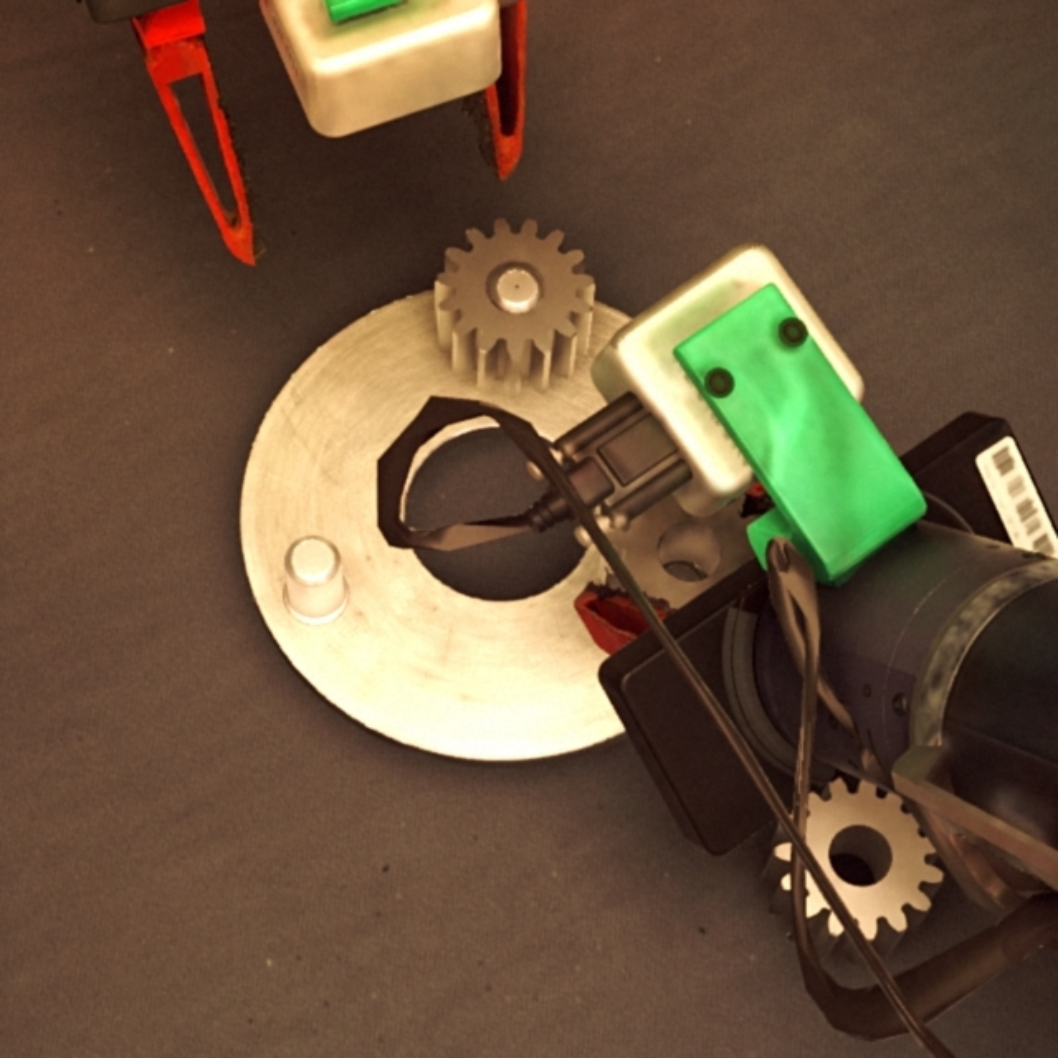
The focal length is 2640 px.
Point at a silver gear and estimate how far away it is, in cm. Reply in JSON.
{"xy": [465, 288], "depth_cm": 69.7}
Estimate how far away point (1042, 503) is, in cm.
59.4
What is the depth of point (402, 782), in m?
0.680
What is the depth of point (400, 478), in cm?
52.1
